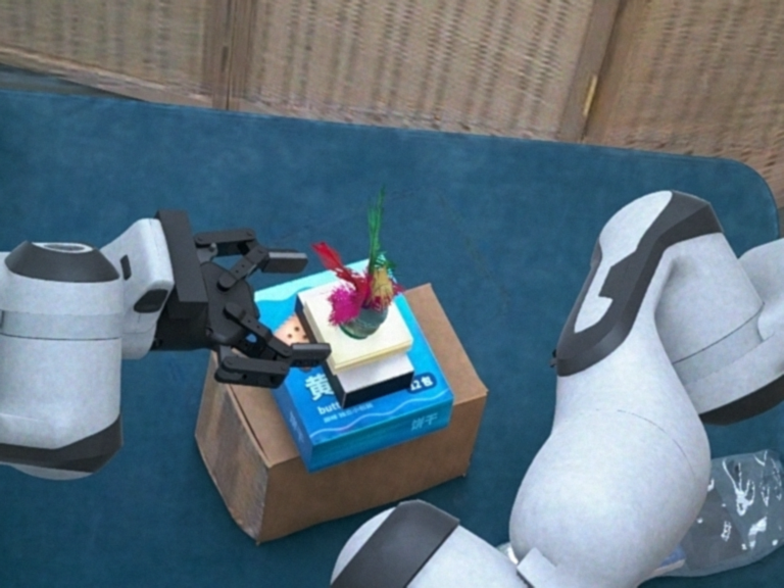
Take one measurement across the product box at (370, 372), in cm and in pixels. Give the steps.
Actual size ~ 7.4 cm
Opposite edges: (330, 386), (410, 360)
Size in pixels = sqrt((410 - 330)**2 + (386 - 360)**2) = 84 px
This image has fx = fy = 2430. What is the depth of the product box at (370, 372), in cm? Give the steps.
Depth = focal length * actual size / size in pixels = 2430 * 7.4 / 84 = 214.1 cm
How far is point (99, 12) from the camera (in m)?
3.309
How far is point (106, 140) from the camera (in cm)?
252.1
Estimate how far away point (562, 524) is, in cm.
151.6
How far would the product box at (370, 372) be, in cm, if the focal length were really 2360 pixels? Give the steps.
Depth = focal length * actual size / size in pixels = 2360 * 7.4 / 84 = 207.9 cm
